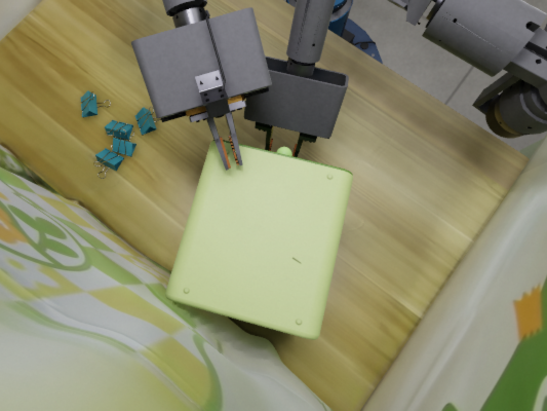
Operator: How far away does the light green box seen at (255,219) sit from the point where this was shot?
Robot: 44.1 centimetres.
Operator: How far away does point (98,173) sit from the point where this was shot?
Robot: 67.3 centimetres.
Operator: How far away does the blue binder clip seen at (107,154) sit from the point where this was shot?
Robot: 66.7 centimetres.
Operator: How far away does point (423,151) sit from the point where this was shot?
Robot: 70.2 centimetres.
